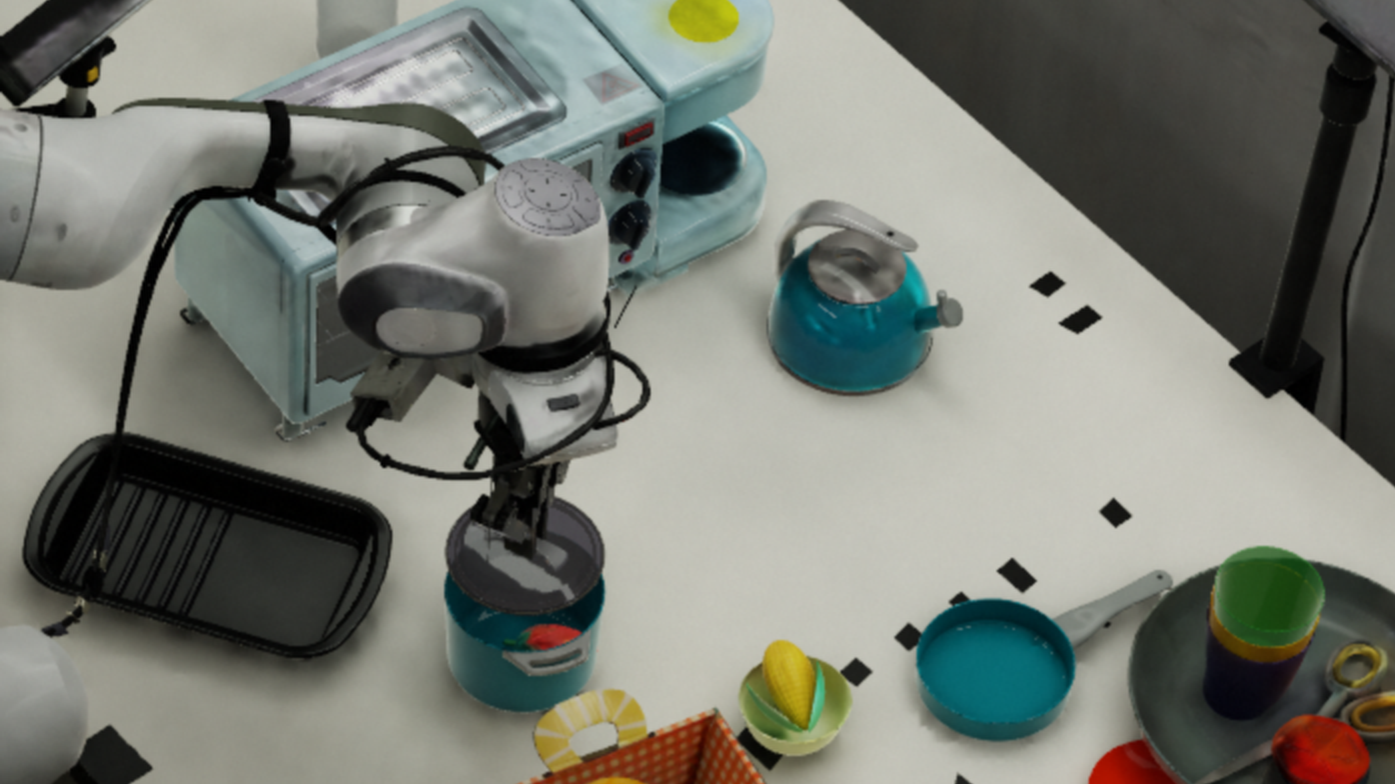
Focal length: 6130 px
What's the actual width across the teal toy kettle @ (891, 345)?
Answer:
0.15 metres
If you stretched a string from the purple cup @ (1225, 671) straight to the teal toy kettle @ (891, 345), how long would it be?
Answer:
0.39 metres
